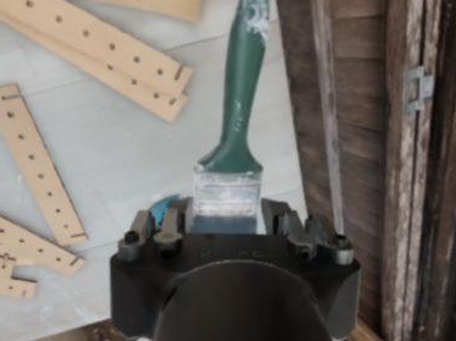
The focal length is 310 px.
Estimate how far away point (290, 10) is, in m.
0.72
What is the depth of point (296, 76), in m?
0.80
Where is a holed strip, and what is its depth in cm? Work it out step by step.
Pixel: (29, 172)
Edge pixels: (20, 171), (50, 156)
Size in the image = √((50 − 20)² + (171 − 156)²) = 34 px
Physical size ≈ 3.7 cm
Distance from the camera = focal length × physical size / size in the image = 310 × 3.7 / 34 = 33.7 cm
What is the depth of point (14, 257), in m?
0.39
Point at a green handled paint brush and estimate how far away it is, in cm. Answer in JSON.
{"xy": [239, 181], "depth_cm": 21.9}
